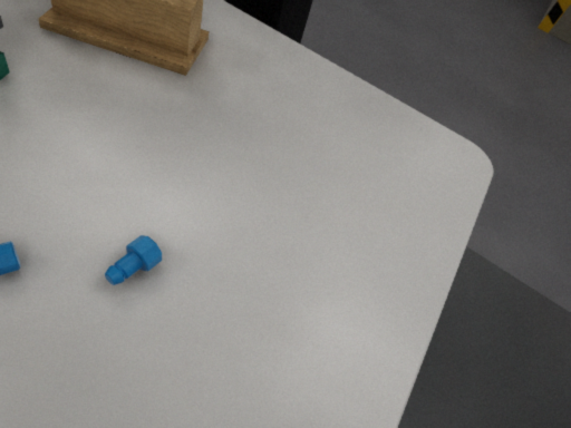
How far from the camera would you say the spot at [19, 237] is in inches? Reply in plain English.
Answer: From the viewpoint of this photo, the spot at [19, 237] is 11 in away.
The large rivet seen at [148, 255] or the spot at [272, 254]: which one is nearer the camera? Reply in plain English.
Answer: The large rivet seen at [148, 255] and the spot at [272, 254] differ in depth, and the closer of them is the large rivet seen at [148, 255].
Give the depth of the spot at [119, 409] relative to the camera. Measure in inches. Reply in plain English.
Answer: The depth of the spot at [119, 409] is 10 in.
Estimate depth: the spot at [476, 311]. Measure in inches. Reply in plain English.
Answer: The camera's distance to the spot at [476, 311] comes out to 52 in.
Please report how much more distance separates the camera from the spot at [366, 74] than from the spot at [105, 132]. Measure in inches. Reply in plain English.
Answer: The front-to-back separation from the spot at [105, 132] back to the spot at [366, 74] is 63 in.
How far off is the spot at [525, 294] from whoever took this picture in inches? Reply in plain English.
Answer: The z-distance from the camera to the spot at [525, 294] is 55 in.
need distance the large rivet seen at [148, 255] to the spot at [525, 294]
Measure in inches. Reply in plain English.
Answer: Going straight from the large rivet seen at [148, 255] to the spot at [525, 294] covers 57 in.
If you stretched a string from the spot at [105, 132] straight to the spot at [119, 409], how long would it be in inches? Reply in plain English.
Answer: The segment joining the spot at [105, 132] and the spot at [119, 409] has a length of 9 in.
